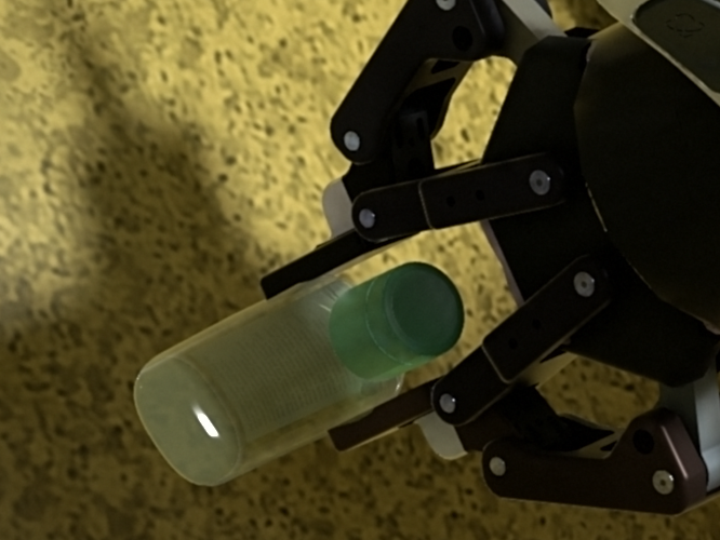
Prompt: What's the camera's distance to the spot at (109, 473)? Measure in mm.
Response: about 1108 millimeters

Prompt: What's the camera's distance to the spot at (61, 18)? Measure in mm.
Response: about 1139 millimeters

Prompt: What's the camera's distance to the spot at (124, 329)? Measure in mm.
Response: about 1122 millimeters

